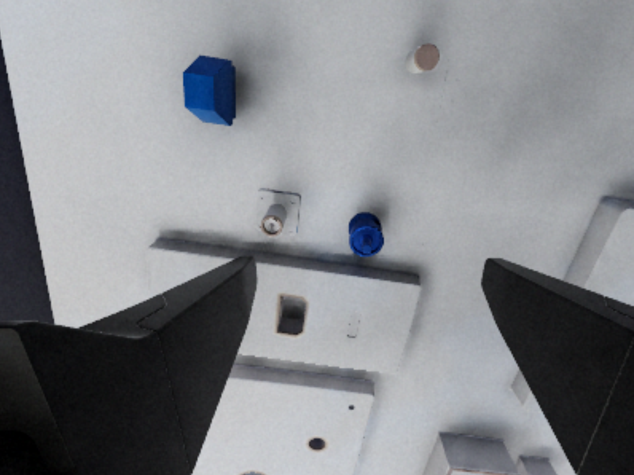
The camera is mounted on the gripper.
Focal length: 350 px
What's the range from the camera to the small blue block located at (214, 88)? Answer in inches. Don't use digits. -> Four inches.
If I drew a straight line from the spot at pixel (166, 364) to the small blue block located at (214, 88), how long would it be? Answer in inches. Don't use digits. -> Three inches.
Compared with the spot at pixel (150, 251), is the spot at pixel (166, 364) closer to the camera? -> Yes.
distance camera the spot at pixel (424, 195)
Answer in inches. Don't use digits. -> Five inches.
